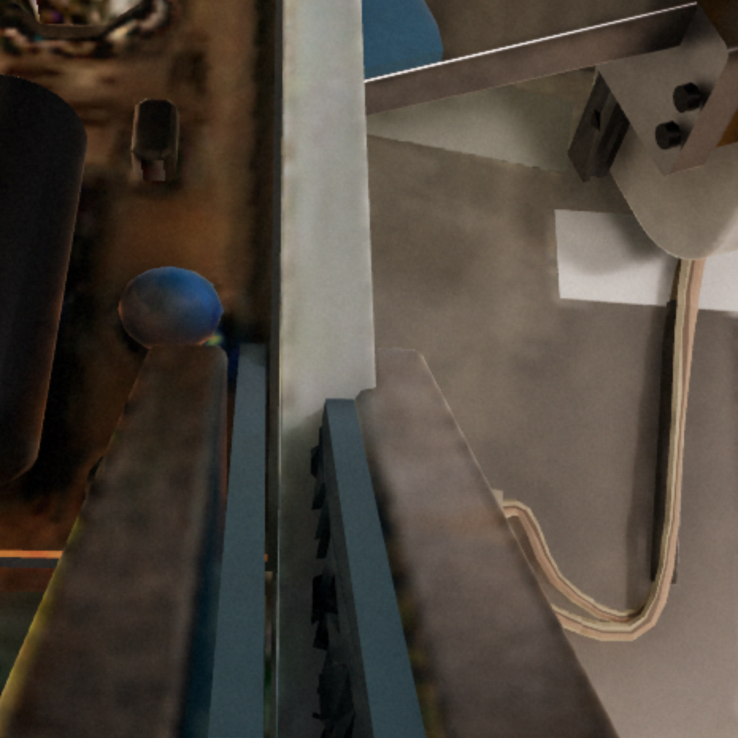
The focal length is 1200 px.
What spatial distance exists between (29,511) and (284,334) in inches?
1.36

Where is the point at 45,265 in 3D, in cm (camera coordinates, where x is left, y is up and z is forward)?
(2.9, 0.9, 10.5)

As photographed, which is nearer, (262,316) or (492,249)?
(262,316)

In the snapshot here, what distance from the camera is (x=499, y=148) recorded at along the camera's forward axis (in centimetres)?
24.3

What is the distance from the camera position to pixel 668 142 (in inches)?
6.99

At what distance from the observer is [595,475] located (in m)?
0.209

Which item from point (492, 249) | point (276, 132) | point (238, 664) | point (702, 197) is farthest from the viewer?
point (492, 249)

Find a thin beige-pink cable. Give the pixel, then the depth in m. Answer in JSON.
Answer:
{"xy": [692, 283], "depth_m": 0.227}

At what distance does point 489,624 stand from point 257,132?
8.9 cm

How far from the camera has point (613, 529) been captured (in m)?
0.204

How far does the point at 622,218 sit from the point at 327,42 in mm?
148

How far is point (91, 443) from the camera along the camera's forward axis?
0.109m

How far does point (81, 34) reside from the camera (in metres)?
0.137

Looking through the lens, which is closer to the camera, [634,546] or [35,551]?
[35,551]

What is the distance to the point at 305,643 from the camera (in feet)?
0.240

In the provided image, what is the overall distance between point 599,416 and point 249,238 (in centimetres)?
10.8

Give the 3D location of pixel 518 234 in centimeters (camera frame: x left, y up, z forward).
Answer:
(-2.8, 2.6, 23.3)

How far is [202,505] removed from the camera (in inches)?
2.50
